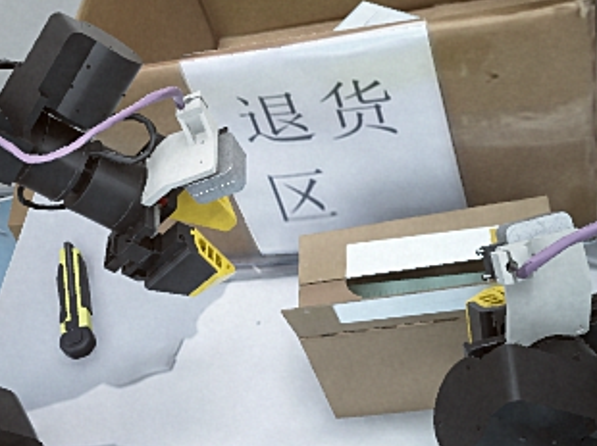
> Depth-wise, how much farther is point (332, 252) than point (128, 195) in cm?
13.9 cm
> What's the spatial distance between point (62, 49) and point (128, 195) in cm?
12.3 cm
> I'd like the distance from the camera to point (262, 381). In cm, please.
96.5 cm
> Point (137, 418) — depth in cm?
97.4 cm
